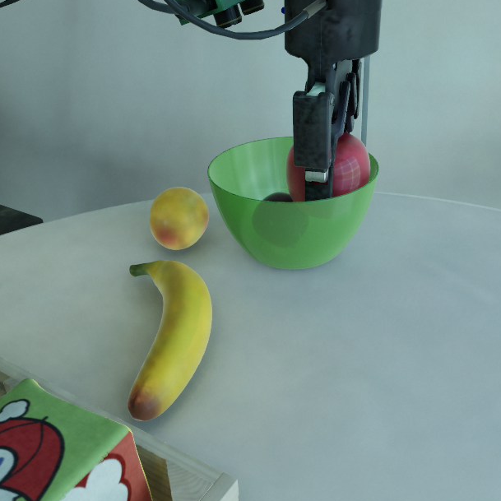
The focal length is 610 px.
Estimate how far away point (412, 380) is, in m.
0.43
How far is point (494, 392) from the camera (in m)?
0.41
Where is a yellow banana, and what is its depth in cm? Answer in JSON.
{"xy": [175, 340], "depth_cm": 41.6}
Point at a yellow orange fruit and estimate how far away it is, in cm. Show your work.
Position in the image: (176, 215)
Endpoints: (155, 240), (199, 195)
Span in the image = √((199 - 155)² + (240 - 195)²) = 63 px
True span ≈ 5.9 cm
Distance = focal length × true span / span in the image = 610 × 5.9 / 63 = 57.1 cm
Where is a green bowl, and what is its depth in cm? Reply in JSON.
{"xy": [256, 163], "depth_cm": 61.2}
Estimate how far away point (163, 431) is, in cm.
39.5
